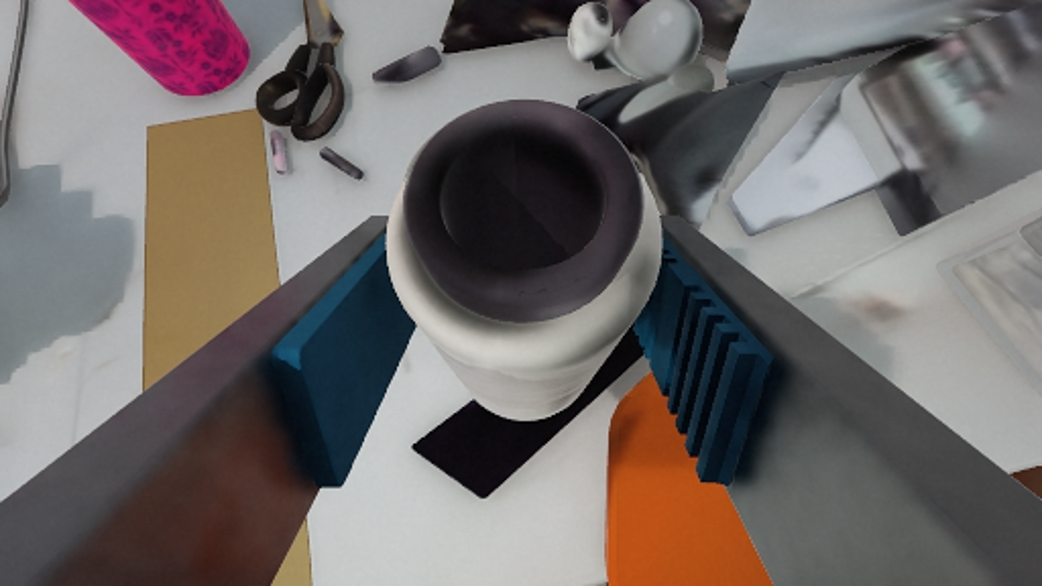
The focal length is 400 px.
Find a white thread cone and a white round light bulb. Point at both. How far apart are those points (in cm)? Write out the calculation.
White thread cone: at (489, 232), depth ~ 8.5 cm
White round light bulb: at (631, 51), depth ~ 34.7 cm
Difference in the image plane ~ 22.1 cm
Depth difference = 34.7 - 8.5 = 26.2 cm
Total distance = sqrt(difference in the image plane**2 + depth difference**2) = sqrt(22.1**2 + 26.2**2) = 34.3 cm
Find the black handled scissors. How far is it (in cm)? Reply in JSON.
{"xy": [316, 11], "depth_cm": 40.5}
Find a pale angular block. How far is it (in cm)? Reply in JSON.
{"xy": [813, 182], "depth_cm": 33.5}
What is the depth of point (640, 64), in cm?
34.9
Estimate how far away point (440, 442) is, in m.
0.261
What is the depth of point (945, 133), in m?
0.317
